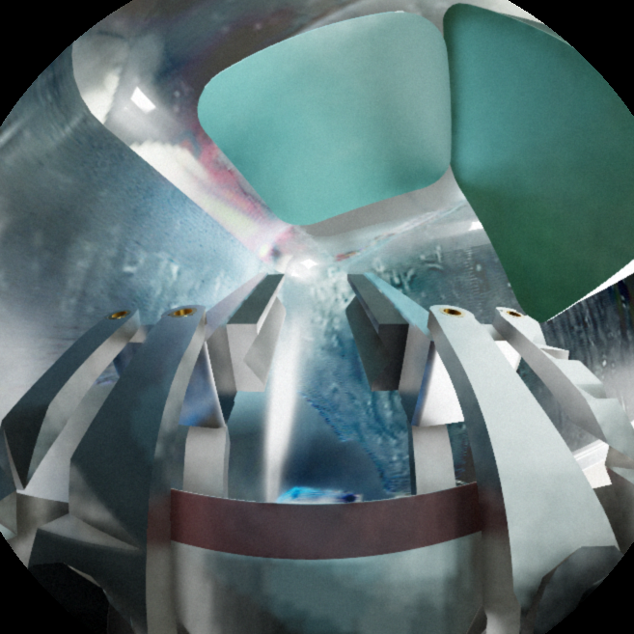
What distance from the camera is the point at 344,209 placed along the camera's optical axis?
0.580 feet

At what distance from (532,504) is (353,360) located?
21.3 cm

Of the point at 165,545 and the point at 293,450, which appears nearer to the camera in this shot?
the point at 165,545

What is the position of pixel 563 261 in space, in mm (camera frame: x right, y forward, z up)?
(96, 68, 24)

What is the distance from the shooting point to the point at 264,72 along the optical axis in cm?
7.8

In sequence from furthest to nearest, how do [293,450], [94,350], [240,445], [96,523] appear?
1. [293,450]
2. [240,445]
3. [94,350]
4. [96,523]

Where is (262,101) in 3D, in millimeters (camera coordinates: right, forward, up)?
(-26, 92, 102)

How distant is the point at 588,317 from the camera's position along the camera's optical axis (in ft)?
0.493

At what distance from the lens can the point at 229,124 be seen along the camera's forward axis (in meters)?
0.100

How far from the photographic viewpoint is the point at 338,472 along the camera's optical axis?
20.3 cm

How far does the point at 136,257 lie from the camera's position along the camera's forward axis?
10.0cm

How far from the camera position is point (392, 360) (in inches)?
2.47

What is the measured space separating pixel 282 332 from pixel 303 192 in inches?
4.52

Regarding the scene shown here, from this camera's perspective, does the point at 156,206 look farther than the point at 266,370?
Yes

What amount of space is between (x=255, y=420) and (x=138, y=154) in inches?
7.83

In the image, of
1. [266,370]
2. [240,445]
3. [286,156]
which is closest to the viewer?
[266,370]

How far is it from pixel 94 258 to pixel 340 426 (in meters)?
0.212

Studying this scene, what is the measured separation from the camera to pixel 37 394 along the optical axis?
0.019 meters

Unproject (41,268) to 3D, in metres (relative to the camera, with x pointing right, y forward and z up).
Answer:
(-0.102, 0.057, 0.020)

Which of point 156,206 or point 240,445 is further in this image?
point 240,445

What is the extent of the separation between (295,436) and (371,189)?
0.691ft

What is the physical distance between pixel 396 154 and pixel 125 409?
17.2 centimetres

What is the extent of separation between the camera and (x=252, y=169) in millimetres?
130
